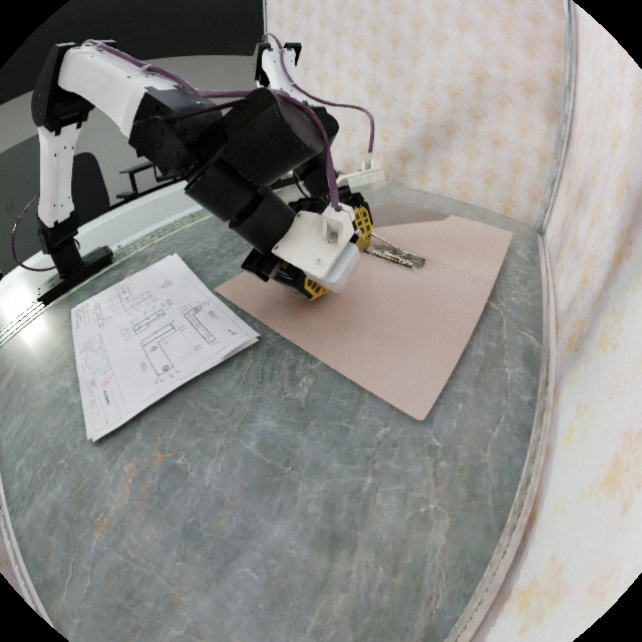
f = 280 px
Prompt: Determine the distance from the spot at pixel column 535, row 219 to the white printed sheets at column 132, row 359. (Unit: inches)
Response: 38.7

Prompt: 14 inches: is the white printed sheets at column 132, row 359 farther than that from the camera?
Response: No.

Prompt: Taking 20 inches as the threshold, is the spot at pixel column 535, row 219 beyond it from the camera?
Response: Yes.

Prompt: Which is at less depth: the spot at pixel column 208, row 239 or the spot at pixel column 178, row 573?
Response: spot at pixel column 178, row 573

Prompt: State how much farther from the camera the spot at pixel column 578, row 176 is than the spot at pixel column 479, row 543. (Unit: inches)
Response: 8.2

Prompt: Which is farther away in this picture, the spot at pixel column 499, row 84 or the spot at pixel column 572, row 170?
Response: spot at pixel column 499, row 84

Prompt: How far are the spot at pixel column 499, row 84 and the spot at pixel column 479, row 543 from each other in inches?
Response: 37.2

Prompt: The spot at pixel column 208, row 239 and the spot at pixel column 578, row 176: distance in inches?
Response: 30.3

